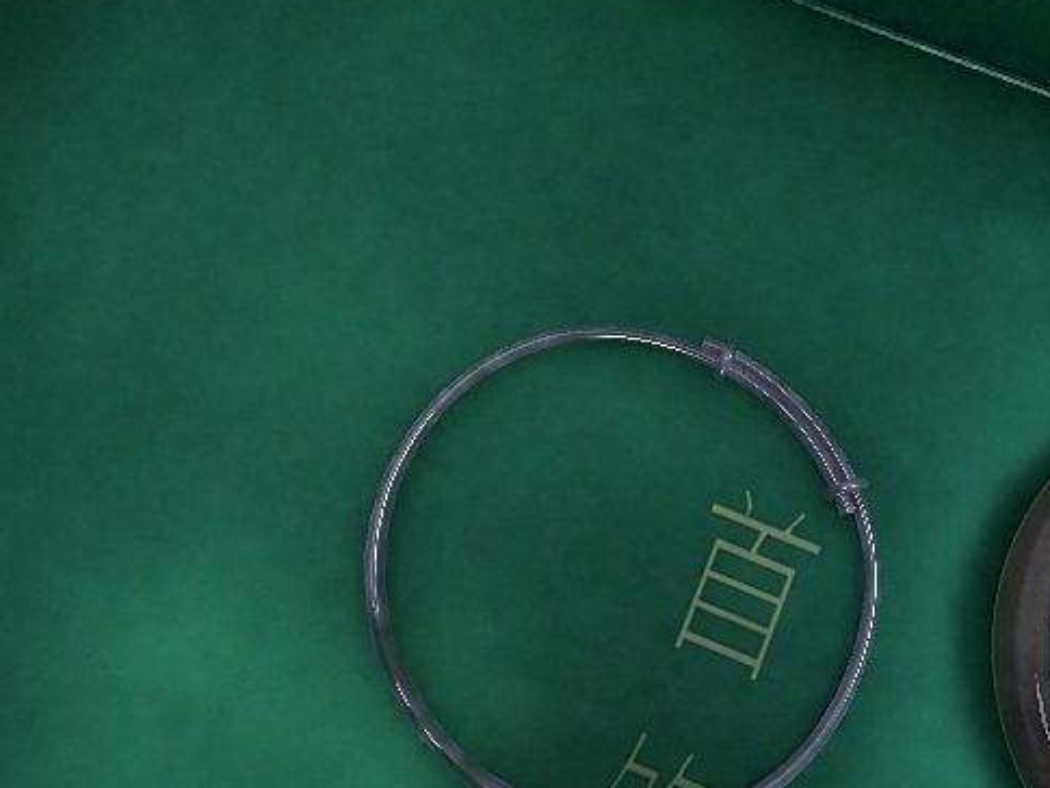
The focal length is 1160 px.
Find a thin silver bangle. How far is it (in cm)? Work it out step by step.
Location: (815, 442)
Edge pixels: (366, 584), (881, 584)
Apparent size = 881 - 366 = 515 px
Actual size ~ 6.9 cm
Depth = focal length * actual size / apparent size = 1160 * 6.9 / 515 = 15.5 cm
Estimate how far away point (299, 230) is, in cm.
16.9
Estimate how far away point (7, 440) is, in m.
0.162
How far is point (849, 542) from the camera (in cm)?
16.0
